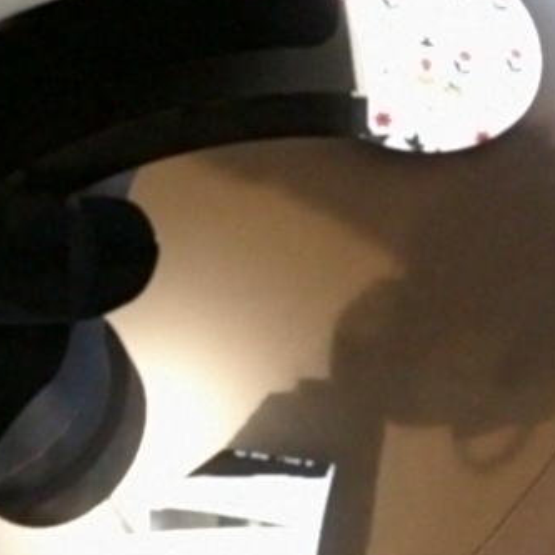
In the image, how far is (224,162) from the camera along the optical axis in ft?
0.528

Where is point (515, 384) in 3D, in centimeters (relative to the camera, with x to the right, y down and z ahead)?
(8.0, 3.5, 14.7)

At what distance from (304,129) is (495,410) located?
0.509 feet

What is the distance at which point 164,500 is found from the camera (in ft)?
0.315

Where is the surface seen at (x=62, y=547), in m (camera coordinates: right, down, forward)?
(-0.084, 0.098, 0.151)

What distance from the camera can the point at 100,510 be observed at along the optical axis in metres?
0.144

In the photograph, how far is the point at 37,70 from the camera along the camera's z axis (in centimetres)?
1.8

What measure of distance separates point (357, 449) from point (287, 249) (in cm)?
6.9

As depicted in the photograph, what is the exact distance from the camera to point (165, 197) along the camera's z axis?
0.528 ft

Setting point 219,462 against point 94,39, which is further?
point 219,462

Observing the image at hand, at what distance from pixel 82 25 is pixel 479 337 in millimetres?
152

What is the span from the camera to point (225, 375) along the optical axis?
153 millimetres

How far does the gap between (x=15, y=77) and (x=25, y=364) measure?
12 millimetres

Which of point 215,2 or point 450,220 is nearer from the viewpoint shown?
point 215,2

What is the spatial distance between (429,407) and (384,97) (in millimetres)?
104

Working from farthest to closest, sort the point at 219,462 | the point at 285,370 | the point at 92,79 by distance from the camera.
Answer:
the point at 285,370
the point at 219,462
the point at 92,79

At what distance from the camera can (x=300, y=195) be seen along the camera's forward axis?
0.518 ft

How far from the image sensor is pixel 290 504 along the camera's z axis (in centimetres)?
10.0

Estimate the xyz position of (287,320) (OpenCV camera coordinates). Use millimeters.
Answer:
(3, 14, 154)

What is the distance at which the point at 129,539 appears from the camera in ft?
0.251

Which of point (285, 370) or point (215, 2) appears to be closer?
point (215, 2)

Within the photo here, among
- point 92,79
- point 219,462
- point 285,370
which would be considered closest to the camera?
point 92,79
